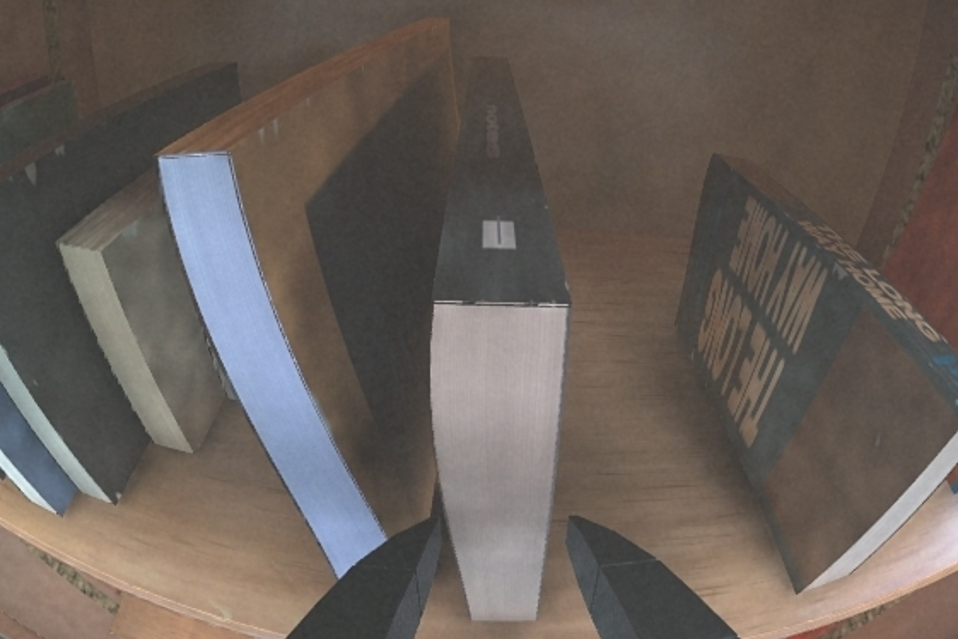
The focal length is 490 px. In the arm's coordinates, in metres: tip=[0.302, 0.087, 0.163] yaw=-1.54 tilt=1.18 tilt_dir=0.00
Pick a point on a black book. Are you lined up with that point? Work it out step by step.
Black book: pixel (64, 410)
Where the gripper would land if lowered straight down: (483, 622)
Gap right in the image ≈ -0.157 m
Gap up in the image ≈ 0.029 m
Image right, in the arm's axes = (cos(yaw), sin(yaw)) = (cos(-1.54), sin(-1.54)) = (0.031, -1.000)
Image up, in the arm's axes = (-sin(yaw), cos(yaw)) = (1.000, 0.031)
Move = gap right × image right + gap up × image up = -0.157 × (0.031, -1.000) + 0.029 × (1.000, 0.031) = (0.024, 0.158) m
Goal = tip + move = (0.302, 0.087) + (0.024, 0.158) = (0.326, 0.245) m
Length of the move = √(0.024² + 0.158²) = 0.160 m
Lined up (within 0.02 m)? 0.160 ≥ 0.02, so no
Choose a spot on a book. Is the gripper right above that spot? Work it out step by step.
Book: pixel (128, 274)
Where the gripper would land if lowered straight down: (483, 622)
Gap right in the image ≈ -0.129 m
Gap up in the image ≈ 0.066 m
Image right, in the arm's axes = (cos(yaw), sin(yaw)) = (cos(-1.54), sin(-1.54)) = (0.031, -1.000)
Image up, in the arm's axes = (-sin(yaw), cos(yaw)) = (1.000, 0.031)
Move = gap right × image right + gap up × image up = -0.129 × (0.031, -1.000) + 0.066 × (1.000, 0.031) = (0.062, 0.131) m
Goal = tip + move = (0.302, 0.087) + (0.062, 0.131) = (0.364, 0.218) m
Length of the move = √(0.062² + 0.131²) = 0.145 m
Lined up (within 0.02 m)? 0.145 ≥ 0.02, so no
